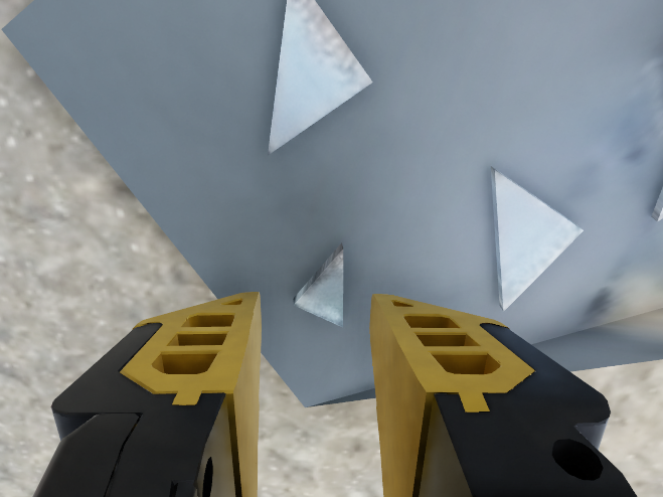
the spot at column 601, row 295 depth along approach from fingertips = 5 mm.
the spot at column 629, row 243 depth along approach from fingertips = 5 mm.
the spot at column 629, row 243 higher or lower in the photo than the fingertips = Higher.
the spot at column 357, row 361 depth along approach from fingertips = 7 mm.
